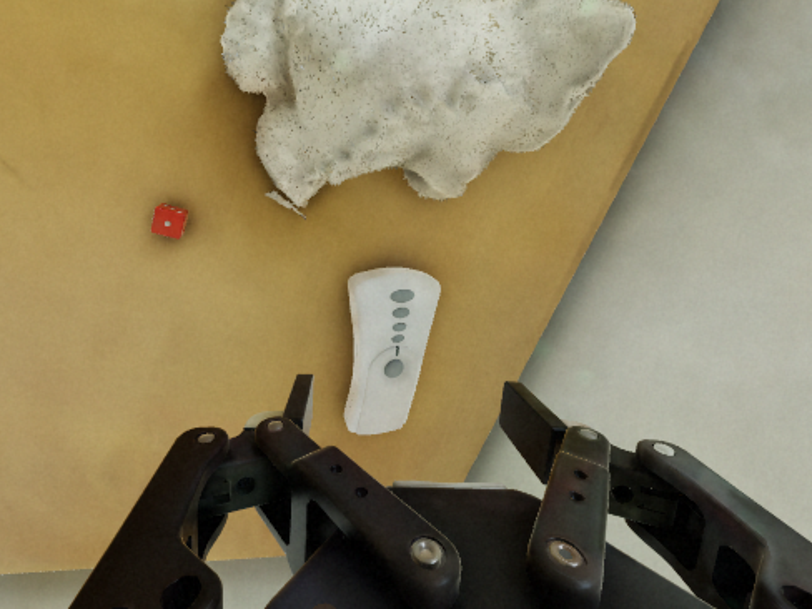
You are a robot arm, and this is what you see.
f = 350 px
fingers to the white remote control near <411, 302> forward along the approach axis - 67 mm.
the spot at pixel <80, 398> in-plane fingertip correction - Left 193 mm, down 32 mm.
jaws-to-spot at pixel <678, 290> translation - Right 213 mm, up 29 mm, forward 89 mm.
planar end effector move to the white remote control near <411, 302> - Right 15 mm, up 27 mm.
